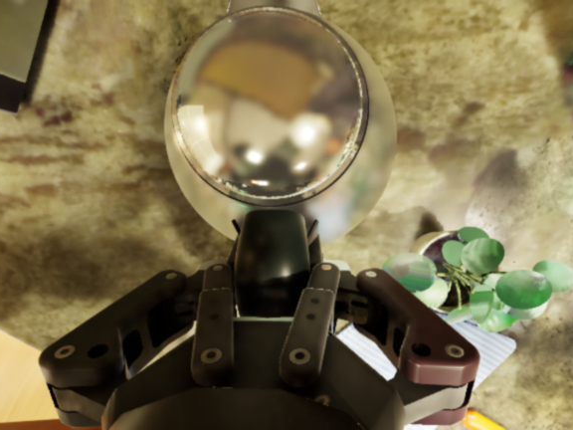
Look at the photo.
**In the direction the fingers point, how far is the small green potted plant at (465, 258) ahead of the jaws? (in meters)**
0.053 m forward.

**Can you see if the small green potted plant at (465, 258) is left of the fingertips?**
No

